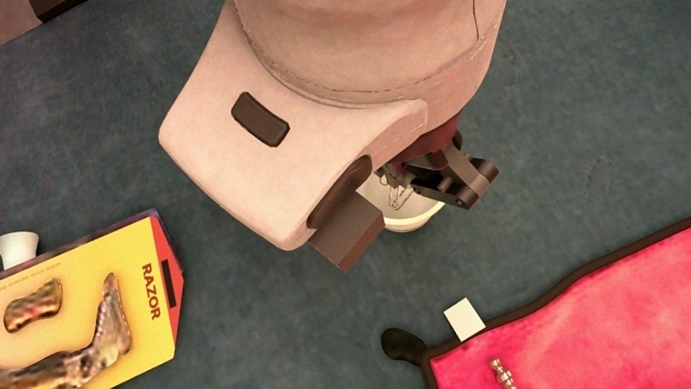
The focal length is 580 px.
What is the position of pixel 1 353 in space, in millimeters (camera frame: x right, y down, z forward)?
(-265, 122, 449)

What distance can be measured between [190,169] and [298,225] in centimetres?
4.4

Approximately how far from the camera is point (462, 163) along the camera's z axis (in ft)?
0.94

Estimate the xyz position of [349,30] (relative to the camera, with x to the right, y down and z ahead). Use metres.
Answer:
(0.001, -0.041, 0.145)

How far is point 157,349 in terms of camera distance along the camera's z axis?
0.46m

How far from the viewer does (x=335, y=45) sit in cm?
15.4

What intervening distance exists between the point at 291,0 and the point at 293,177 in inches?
2.70

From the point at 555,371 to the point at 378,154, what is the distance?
30.0 cm

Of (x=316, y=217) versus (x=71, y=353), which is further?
(x=71, y=353)

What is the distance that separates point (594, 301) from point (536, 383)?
0.07 meters

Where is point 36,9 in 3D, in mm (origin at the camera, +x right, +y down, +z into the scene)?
(-292, -175, 552)

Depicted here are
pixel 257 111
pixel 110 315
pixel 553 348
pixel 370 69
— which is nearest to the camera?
pixel 370 69

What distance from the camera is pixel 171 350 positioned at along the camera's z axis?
0.46m

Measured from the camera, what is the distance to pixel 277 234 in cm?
19.0

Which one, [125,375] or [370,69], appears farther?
[125,375]

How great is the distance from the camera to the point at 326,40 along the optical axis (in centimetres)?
15.3

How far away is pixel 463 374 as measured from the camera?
1.414ft

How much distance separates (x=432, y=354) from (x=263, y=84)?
0.30 m

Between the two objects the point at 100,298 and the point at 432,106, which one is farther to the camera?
the point at 100,298

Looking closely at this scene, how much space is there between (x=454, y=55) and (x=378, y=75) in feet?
0.07

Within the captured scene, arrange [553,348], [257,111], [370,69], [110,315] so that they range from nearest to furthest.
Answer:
[370,69]
[257,111]
[553,348]
[110,315]

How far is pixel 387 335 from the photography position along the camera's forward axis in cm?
44.3

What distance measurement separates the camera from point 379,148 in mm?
194
